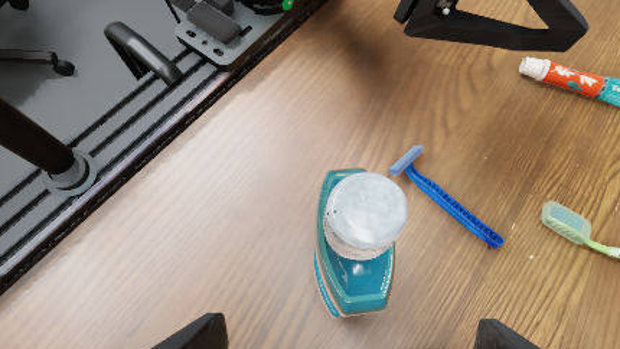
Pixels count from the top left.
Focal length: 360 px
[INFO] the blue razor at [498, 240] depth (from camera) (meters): 0.296
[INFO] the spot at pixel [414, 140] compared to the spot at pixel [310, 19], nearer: spot at pixel [414, 140]
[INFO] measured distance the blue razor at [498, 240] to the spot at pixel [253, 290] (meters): 0.210
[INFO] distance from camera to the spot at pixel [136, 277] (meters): 0.297
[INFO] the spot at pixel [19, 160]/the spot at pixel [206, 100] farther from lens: spot at pixel [19, 160]
